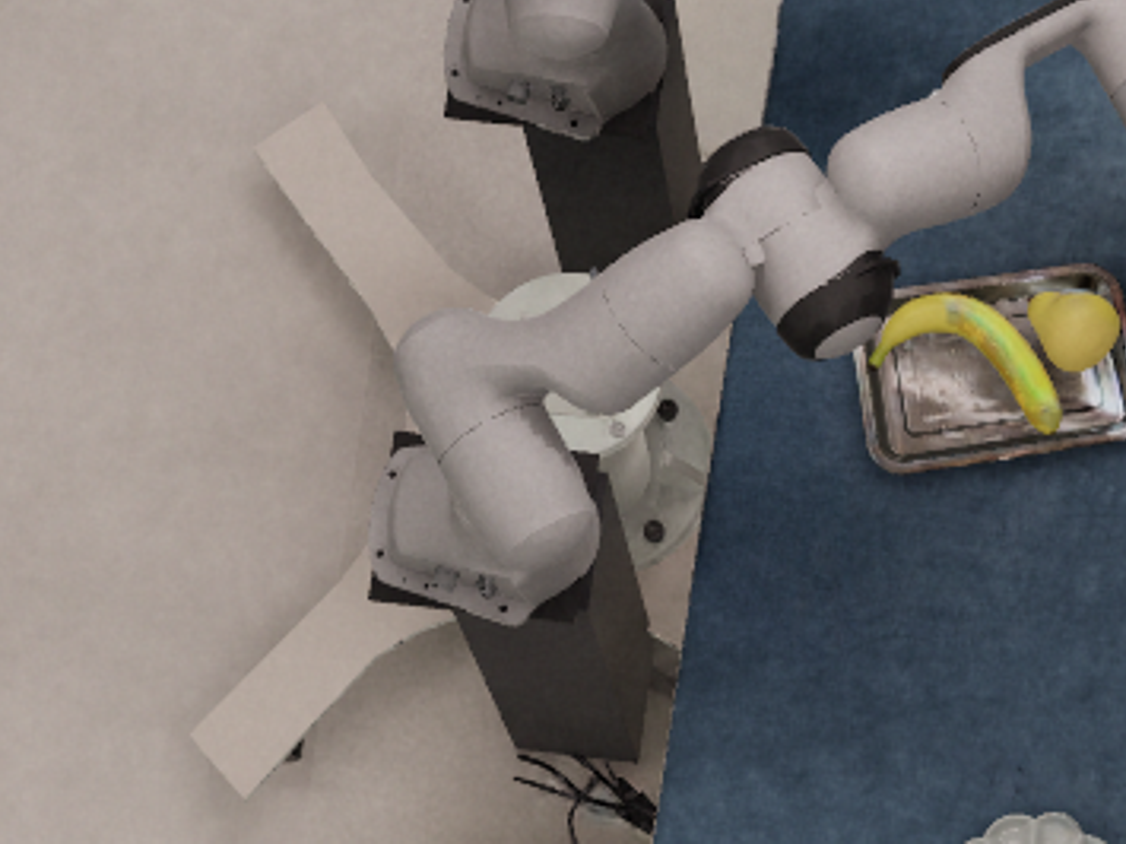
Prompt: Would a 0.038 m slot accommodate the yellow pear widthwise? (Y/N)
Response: N

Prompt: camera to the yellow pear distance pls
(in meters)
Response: ~4.22 m

